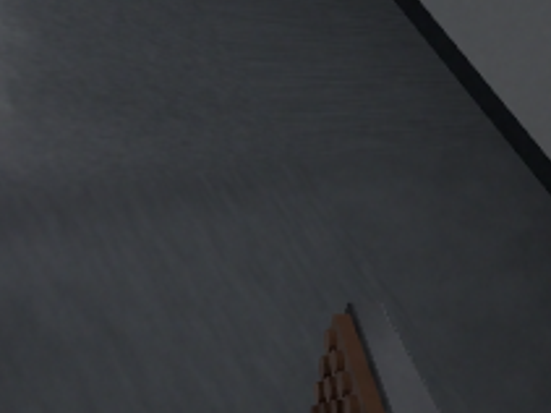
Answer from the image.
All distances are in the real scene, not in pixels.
The vector from the spot at x=27, y=152 to the spot at x=24, y=220 has a length of 0.22 m.
The spot at x=24, y=220 has a depth from the camera of 1.67 m.
Measured from the camera, the spot at x=24, y=338 is 1.48 m away.
